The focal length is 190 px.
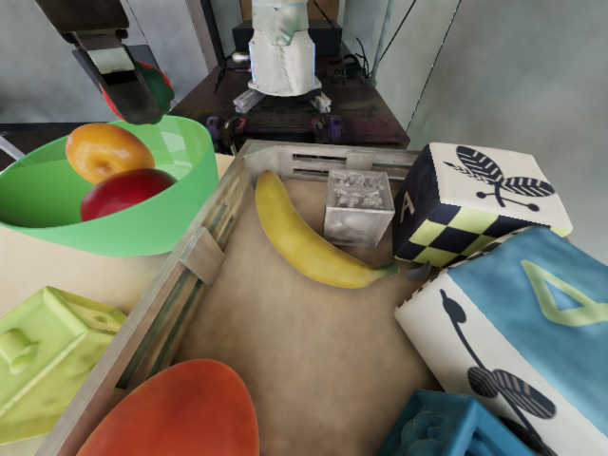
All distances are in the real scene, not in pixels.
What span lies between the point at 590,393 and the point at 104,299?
0.29m

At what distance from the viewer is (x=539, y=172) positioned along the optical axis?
0.449 feet

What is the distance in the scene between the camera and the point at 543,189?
0.13m

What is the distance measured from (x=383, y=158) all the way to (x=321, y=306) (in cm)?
17.4

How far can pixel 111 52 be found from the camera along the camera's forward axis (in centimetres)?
9.6

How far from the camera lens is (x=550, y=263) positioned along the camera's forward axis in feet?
0.30

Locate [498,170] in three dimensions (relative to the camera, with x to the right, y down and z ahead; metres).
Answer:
(0.140, -0.042, 0.137)

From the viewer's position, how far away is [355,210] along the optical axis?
0.15 m

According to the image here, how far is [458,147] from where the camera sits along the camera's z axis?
15.4 centimetres

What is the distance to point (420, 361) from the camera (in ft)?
0.44

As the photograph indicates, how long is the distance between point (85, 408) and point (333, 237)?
17.9 cm

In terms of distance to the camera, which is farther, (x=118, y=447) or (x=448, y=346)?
(x=448, y=346)

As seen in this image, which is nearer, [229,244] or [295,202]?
[229,244]

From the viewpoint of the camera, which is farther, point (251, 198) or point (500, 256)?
point (251, 198)

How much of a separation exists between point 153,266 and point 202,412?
15.9cm

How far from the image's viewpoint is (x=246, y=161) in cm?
21.5

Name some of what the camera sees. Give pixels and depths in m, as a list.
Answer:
- gray cube (347, 199): 0.159 m
- yellow banana (298, 239): 0.157 m

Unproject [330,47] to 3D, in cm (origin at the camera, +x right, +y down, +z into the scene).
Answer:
(11.9, -82.3, 86.4)
